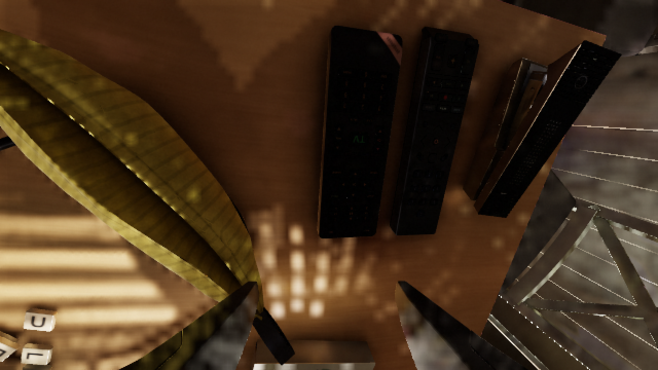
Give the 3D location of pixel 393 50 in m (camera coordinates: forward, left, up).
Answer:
(0.168, -0.046, 0.095)

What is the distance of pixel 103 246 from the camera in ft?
0.630

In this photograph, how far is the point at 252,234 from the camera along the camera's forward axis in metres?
0.216

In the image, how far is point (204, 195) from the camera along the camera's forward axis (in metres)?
0.154

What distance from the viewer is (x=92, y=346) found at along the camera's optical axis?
0.713 feet

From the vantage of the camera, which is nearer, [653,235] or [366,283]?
[366,283]

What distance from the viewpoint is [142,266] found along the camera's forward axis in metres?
0.204

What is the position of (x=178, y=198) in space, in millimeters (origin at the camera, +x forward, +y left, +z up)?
(140, 89, -8)

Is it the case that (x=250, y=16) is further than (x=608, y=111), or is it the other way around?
(x=608, y=111)

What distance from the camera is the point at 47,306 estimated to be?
19.8cm

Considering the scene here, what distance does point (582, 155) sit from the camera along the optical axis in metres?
0.801

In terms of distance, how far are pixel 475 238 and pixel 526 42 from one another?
0.658 feet

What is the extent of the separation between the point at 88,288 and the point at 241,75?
0.220 metres

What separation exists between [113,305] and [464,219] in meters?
0.351

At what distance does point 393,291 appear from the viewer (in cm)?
27.3

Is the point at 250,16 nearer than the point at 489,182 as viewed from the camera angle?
Yes

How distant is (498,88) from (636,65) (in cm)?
91.5
